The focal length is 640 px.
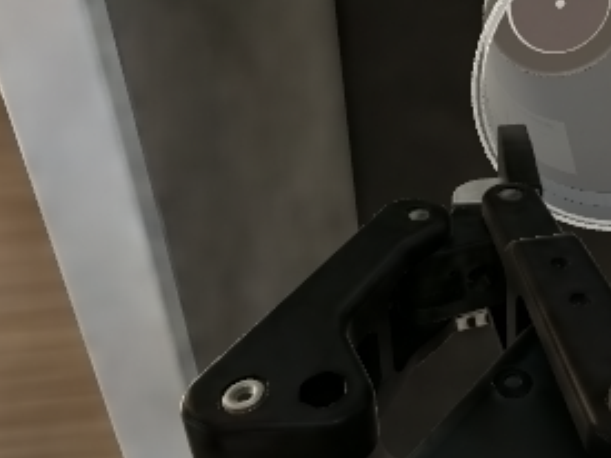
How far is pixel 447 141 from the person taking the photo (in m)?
0.36

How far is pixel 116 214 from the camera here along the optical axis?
12.1 cm

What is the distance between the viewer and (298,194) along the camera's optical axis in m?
0.24

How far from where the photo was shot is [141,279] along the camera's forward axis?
12.8 cm

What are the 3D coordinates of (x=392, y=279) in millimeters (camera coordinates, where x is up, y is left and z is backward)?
(-8, -15, -108)

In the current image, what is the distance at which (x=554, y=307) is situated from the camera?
0.08 m

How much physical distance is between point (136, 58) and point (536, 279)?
76 mm

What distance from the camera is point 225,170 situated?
0.16m

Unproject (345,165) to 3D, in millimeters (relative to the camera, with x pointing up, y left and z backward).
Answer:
(36, -25, -357)

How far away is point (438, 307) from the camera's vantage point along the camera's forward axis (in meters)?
0.12

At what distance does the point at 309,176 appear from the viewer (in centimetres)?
26.0

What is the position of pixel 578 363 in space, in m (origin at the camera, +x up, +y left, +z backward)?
(-0.016, -0.033, -0.075)

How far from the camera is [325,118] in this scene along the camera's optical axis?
0.30 m
